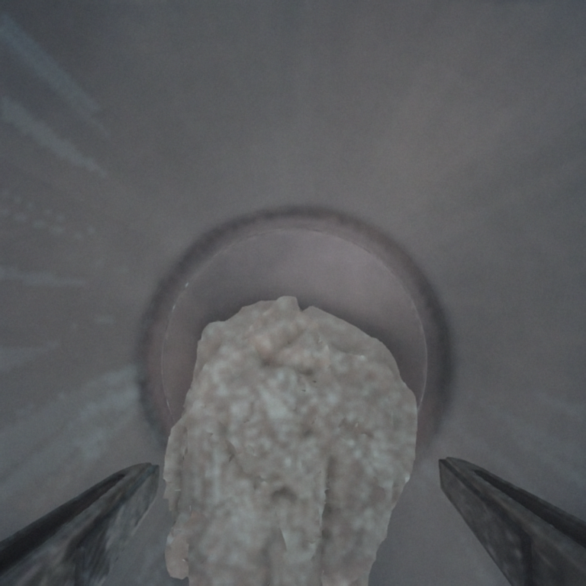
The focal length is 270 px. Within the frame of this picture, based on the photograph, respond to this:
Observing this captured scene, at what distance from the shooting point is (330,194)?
144 millimetres

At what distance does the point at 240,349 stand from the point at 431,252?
0.11m

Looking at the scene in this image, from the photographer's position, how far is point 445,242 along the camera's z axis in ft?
0.42

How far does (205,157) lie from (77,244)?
0.06 metres

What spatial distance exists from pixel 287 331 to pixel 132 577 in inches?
4.26

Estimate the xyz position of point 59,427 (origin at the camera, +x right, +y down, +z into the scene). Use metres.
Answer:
(-0.091, 0.053, 0.105)

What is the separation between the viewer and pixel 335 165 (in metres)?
0.12

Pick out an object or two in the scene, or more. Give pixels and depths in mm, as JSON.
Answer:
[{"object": "white crumpled trash", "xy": [274, 474], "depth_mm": 75}]

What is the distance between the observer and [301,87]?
8.2 centimetres

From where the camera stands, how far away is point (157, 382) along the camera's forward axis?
158mm

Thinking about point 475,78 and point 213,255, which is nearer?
point 475,78

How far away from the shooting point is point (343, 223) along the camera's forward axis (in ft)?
0.54

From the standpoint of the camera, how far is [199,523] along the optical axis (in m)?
0.06

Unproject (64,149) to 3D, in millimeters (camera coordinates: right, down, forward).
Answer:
(-62, -39, 74)

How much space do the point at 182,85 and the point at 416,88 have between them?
0.07 m

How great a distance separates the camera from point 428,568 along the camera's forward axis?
0.358ft

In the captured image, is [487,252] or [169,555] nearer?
[169,555]

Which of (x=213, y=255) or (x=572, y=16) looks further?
(x=213, y=255)
